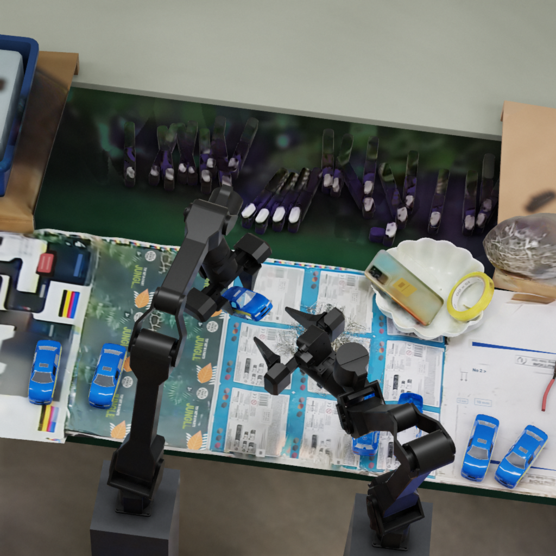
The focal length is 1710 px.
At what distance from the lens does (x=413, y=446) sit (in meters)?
2.692

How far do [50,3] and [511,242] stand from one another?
3.858ft

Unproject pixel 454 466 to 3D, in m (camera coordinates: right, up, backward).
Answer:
(0.322, -0.344, -3.117)

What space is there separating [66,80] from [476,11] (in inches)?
36.50

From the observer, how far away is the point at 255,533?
3.816 metres

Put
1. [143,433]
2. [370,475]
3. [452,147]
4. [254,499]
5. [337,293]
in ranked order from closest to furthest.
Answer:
[143,433]
[370,475]
[337,293]
[452,147]
[254,499]

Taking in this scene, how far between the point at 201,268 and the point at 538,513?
1.267 m

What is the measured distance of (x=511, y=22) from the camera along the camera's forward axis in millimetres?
3755

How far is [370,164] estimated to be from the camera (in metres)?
3.491

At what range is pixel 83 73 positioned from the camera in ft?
11.814

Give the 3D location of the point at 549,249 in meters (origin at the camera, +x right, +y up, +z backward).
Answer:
(0.518, 0.054, -3.259)

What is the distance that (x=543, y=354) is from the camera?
3.262m

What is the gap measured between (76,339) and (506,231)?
2.765 ft

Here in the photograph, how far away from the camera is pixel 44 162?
133.75 inches

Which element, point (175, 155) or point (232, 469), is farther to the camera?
point (232, 469)

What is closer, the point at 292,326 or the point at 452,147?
the point at 292,326

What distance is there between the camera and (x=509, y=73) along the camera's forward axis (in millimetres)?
3670
